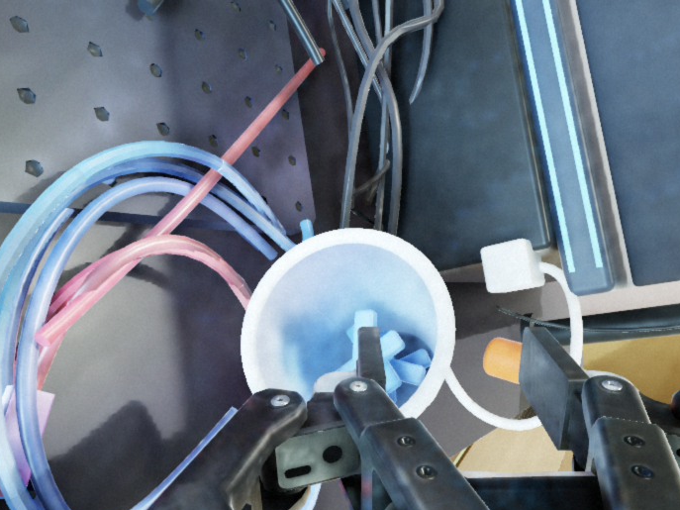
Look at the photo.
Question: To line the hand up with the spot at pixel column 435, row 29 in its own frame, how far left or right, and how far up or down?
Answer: It's 1.8 cm to the right and 12.6 cm up in the gripper's frame.

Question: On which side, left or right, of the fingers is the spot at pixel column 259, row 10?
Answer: Pretty sure it's left.

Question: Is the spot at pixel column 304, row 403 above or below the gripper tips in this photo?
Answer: The spot at pixel column 304, row 403 appears below the gripper tips in the photo.

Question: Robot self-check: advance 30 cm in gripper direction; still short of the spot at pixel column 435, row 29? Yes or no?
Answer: No

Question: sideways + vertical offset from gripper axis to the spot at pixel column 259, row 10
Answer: In the gripper's own frame, pointing the fingers straight at the spot at pixel column 259, row 10 calls for a shift of 8.3 cm to the left and 12.8 cm up.

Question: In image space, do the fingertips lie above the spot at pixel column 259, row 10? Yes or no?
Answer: No.

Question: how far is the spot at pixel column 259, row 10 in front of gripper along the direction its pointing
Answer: 14.9 cm more.

